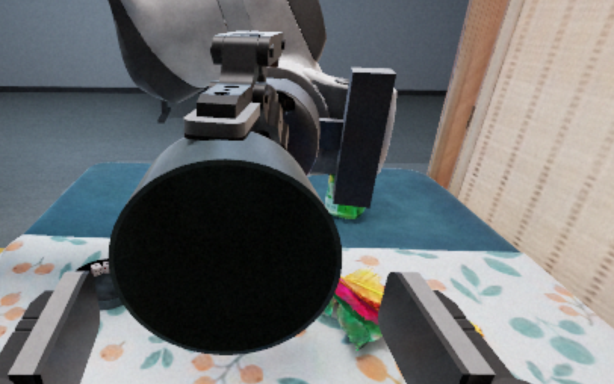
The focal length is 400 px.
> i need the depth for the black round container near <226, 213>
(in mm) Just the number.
191
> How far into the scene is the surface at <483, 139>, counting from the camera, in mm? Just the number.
842
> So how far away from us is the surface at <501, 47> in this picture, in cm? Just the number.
80.0
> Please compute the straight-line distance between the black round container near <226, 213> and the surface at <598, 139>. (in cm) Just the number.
62.6
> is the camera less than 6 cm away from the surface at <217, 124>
No
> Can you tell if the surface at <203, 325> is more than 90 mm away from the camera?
Yes
